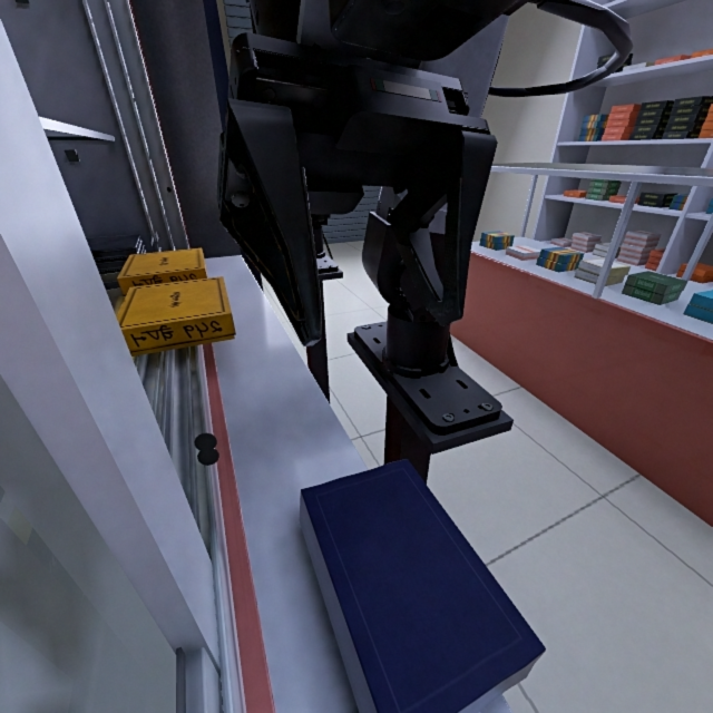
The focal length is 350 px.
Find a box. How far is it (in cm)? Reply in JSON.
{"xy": [443, 657], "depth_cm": 14.7}
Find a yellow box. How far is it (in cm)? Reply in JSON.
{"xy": [193, 322], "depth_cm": 33.8}
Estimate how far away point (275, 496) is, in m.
0.248
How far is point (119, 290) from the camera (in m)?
0.507
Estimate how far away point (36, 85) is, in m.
0.568
